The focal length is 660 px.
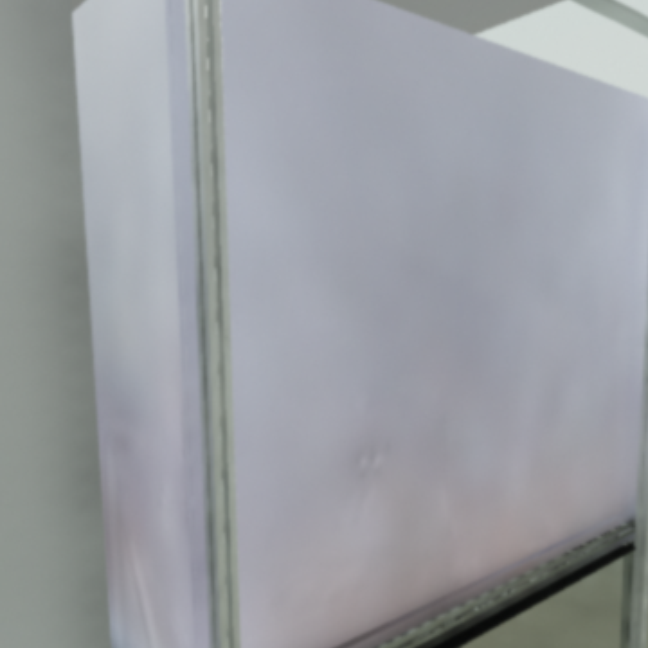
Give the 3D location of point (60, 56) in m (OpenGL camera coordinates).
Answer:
(-0.276, 0.278, -0.706)

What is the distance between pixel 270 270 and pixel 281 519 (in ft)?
1.115

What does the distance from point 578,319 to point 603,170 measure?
316 mm

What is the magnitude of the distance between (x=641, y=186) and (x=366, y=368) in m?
0.915

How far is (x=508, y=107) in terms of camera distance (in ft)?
3.875

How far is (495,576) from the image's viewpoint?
1224 millimetres

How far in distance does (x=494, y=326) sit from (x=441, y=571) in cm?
44.1

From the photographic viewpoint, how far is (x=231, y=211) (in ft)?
2.712

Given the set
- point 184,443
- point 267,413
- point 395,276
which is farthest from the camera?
point 395,276

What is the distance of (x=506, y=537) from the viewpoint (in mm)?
1240

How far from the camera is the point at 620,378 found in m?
1.497

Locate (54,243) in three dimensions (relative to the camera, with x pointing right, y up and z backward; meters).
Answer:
(-0.286, 0.084, -0.704)

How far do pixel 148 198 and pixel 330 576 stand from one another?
59.2cm

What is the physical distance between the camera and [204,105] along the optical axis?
2.459 ft

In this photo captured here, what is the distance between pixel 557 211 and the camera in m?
1.296

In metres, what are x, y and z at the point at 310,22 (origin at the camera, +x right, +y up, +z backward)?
(-0.018, 0.394, -0.897)

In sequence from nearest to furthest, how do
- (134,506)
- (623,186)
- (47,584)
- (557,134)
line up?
(47,584)
(134,506)
(557,134)
(623,186)

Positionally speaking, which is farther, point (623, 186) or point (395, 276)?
point (623, 186)

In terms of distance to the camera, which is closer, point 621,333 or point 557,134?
point 557,134

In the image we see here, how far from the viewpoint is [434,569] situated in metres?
1.107

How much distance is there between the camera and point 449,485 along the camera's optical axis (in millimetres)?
1122

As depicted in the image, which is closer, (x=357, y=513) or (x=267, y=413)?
(x=267, y=413)

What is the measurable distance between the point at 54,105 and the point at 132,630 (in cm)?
75.2
